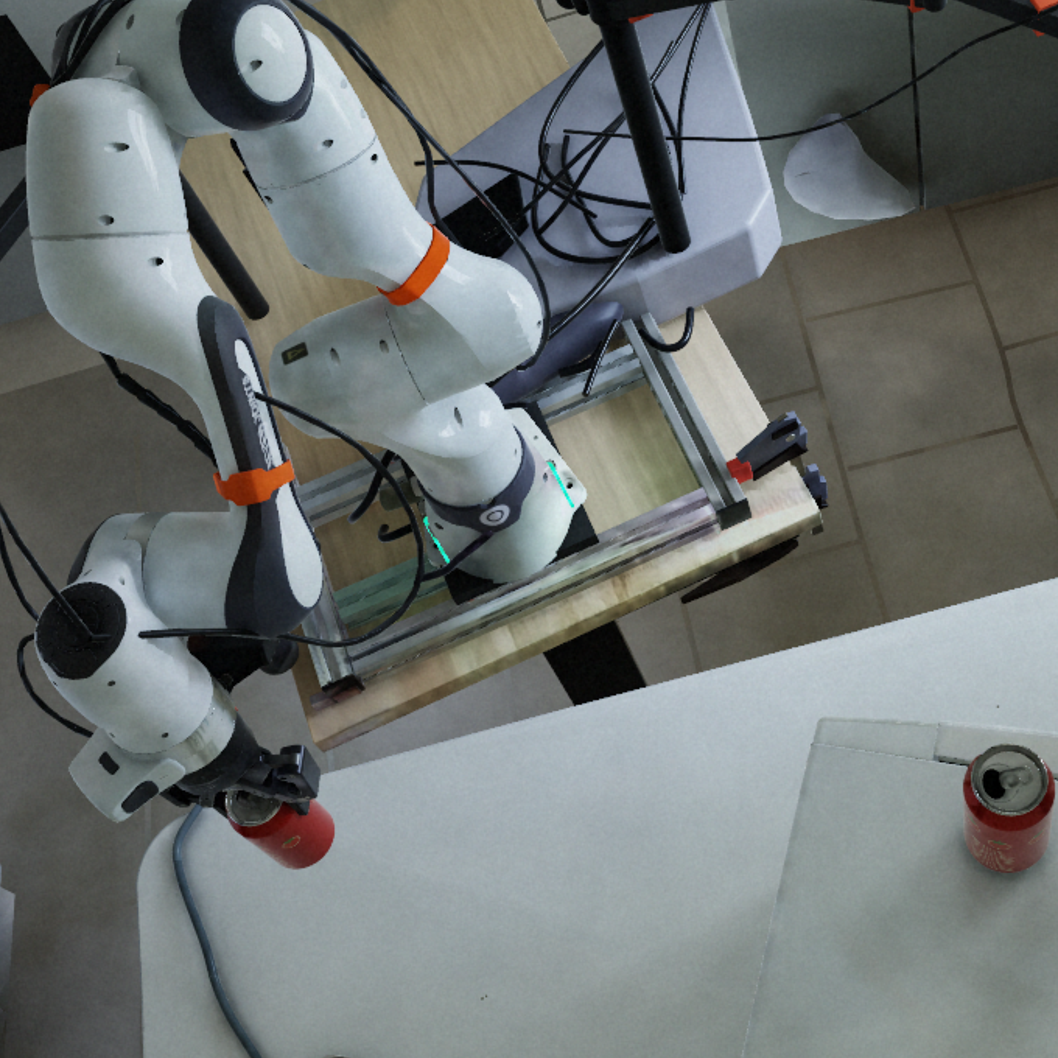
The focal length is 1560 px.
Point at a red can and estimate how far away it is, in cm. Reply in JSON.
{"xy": [998, 831], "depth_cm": 111.1}
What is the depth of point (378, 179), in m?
1.312
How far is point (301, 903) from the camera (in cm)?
160.5
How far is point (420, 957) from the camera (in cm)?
155.8
